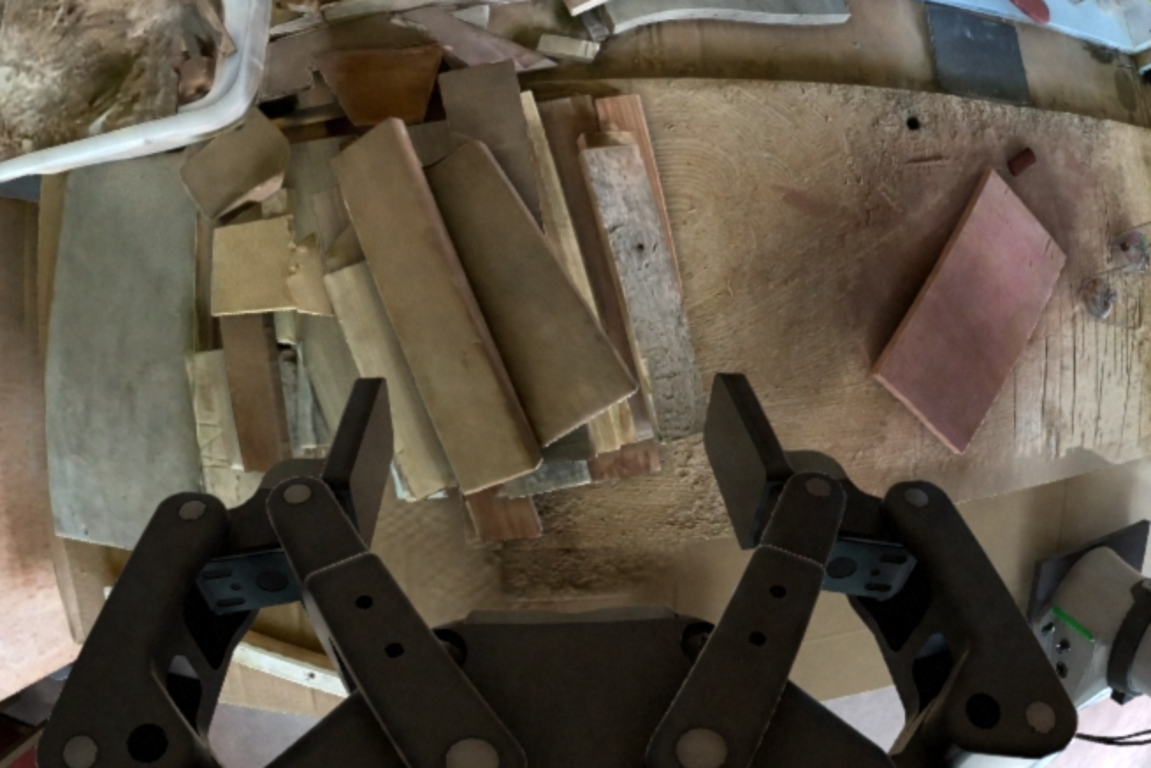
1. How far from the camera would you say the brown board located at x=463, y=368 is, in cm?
It's about 40.2 centimeters away.
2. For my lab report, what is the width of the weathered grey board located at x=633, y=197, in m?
Maybe 0.046 meters.
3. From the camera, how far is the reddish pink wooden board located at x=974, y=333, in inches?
Approximately 19.3 inches.
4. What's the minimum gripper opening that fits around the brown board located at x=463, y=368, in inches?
About 2.3 inches across.
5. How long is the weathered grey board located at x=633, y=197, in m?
0.229 meters.
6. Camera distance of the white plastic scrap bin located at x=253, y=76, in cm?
The camera is 42.8 centimeters from the white plastic scrap bin located at x=253, y=76.
